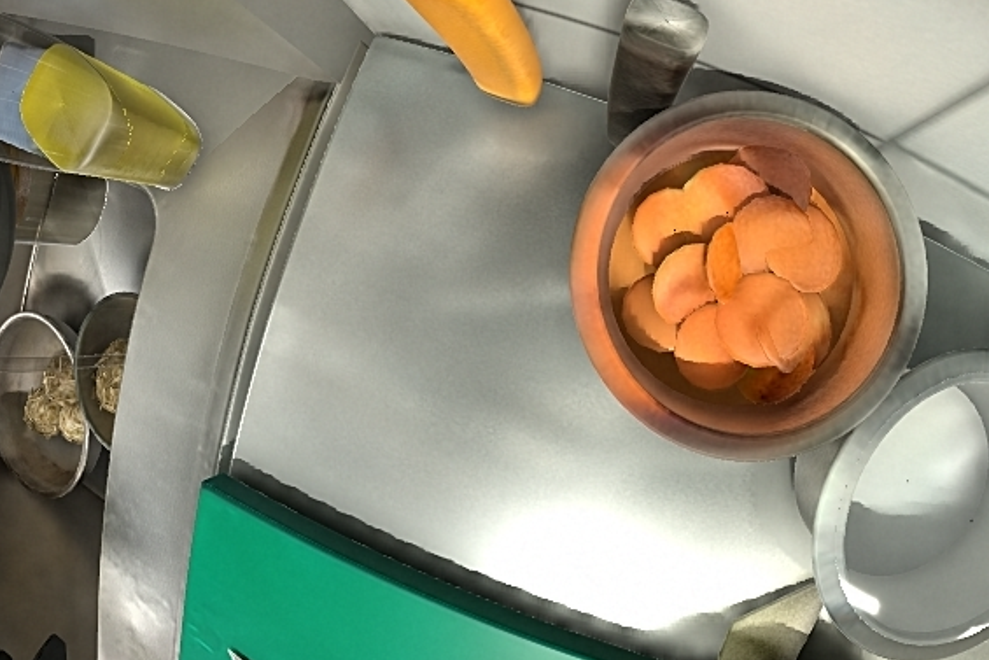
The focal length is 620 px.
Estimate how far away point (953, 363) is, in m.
0.191
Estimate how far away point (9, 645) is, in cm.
36.7
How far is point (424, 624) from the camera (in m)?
0.274
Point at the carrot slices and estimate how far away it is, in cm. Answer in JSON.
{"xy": [767, 305], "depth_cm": 21.5}
